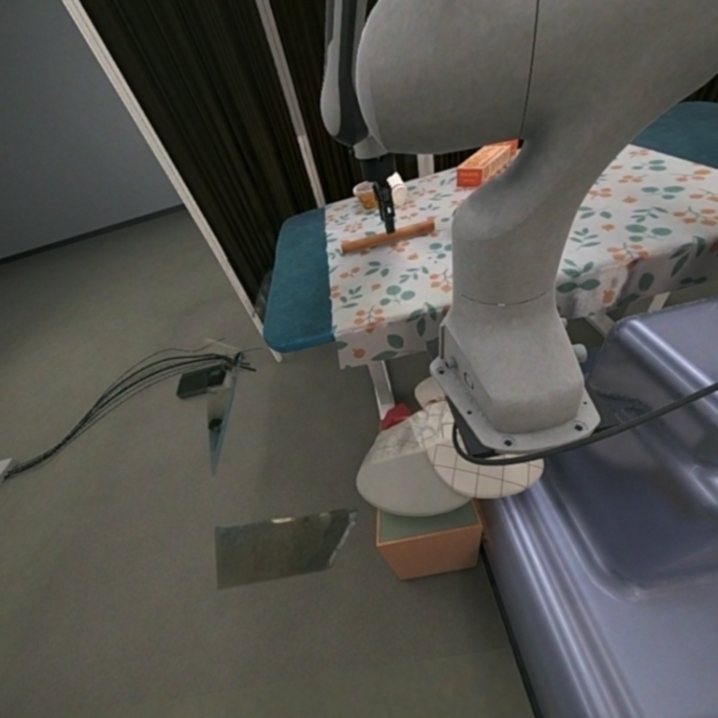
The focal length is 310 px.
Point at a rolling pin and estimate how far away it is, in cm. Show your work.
Location: (349, 246)
Edges: (341, 249), (434, 224)
Size in pixels = √((434 - 341)² + (249 - 224)²) = 96 px
Actual size ≈ 24.0 cm
Distance = focal length · actual size / size in pixels = 310 · 24.0 / 96 = 77.5 cm
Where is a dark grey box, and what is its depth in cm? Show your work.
Location: (194, 389)
Edges: (176, 389), (231, 376)
Size in pixels = √((231 - 176)² + (389 - 376)²) = 57 px
Actual size ≈ 29.6 cm
Distance = focal length · actual size / size in pixels = 310 · 29.6 / 57 = 161.0 cm
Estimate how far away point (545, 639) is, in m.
0.51
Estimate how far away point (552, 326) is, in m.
0.34
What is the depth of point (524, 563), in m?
0.57
